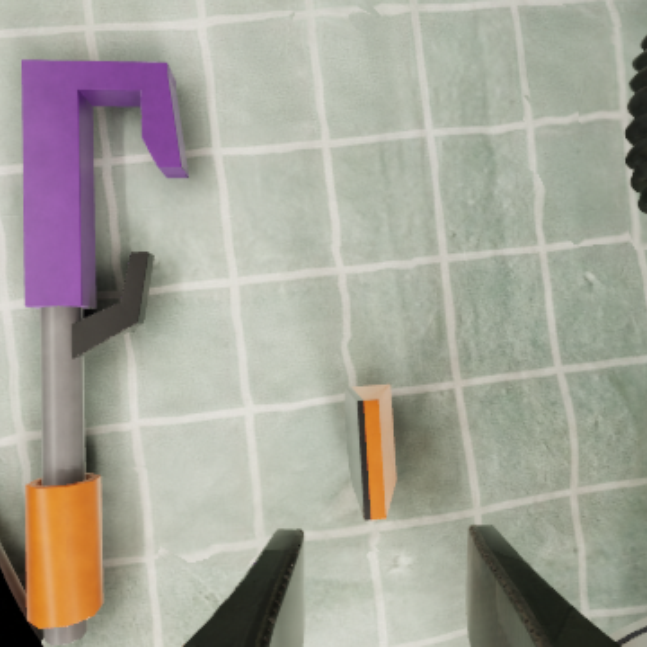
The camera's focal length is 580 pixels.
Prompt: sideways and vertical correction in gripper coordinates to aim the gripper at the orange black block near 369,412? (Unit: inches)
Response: To center the orange black block near 369,412 on the tool axis, the gripper moves 0.1 in left and 0.6 in up.

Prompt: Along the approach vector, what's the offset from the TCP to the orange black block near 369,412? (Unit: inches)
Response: Roughly 1.7 in ahead of the tips.

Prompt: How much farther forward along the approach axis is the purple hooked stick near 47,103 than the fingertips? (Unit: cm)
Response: 9.6 cm in the pointing direction.

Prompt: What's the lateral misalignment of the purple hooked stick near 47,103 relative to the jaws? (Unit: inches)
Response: 4.3 in left to line up with the purple hooked stick near 47,103.

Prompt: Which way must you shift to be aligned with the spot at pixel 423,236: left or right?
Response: Should be right.

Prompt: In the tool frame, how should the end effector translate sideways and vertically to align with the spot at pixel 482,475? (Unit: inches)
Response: The in-plane displacement from the gripper axis to the spot at pixel 482,475 amounts to 1.5 in right and 1.1 in down.

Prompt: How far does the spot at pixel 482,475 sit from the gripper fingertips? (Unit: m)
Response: 0.095 m.

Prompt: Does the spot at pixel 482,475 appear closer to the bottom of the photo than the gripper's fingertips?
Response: No.

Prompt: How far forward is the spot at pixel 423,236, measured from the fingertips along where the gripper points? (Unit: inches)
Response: Roughly 4.4 in ahead of the tips.

